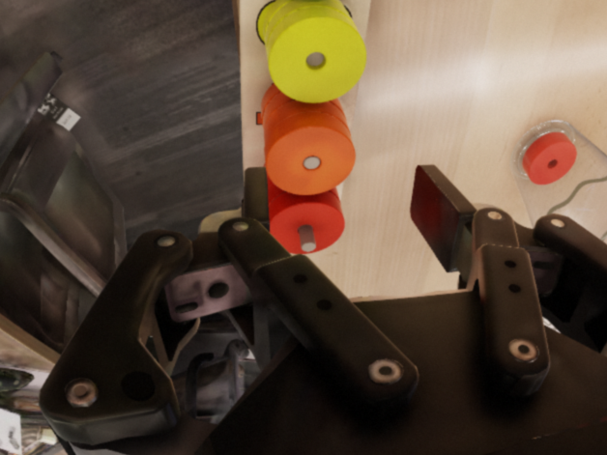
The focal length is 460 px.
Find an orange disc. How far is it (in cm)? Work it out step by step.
Pixel: (320, 130)
Edge pixels: (264, 153), (355, 153)
Apparent size = 355 - 264 = 91 px
True size ≈ 3.6 cm
Depth = focal length * true size / apparent size = 460 * 3.6 / 91 = 18.2 cm
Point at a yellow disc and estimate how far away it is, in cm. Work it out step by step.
Pixel: (344, 62)
Edge pixels: (271, 77), (359, 33)
Apparent size = sqrt((359 - 271)^2 + (77 - 33)^2) = 98 px
True size ≈ 3.6 cm
Depth = focal length * true size / apparent size = 460 * 3.6 / 98 = 16.9 cm
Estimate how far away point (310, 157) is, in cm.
18.5
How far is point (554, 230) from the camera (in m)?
0.11
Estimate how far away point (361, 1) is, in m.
0.18
